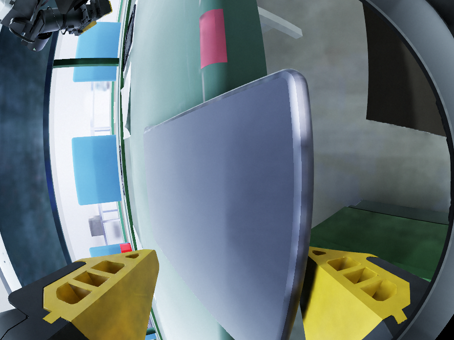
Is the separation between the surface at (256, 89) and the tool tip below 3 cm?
Nope.
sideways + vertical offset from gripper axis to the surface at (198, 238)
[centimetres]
left by 1.6 / down by 1.5
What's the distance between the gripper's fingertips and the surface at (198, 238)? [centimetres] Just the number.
4.0
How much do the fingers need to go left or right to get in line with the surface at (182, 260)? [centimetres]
left by 3.5
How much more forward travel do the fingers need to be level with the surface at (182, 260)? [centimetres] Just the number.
5.6
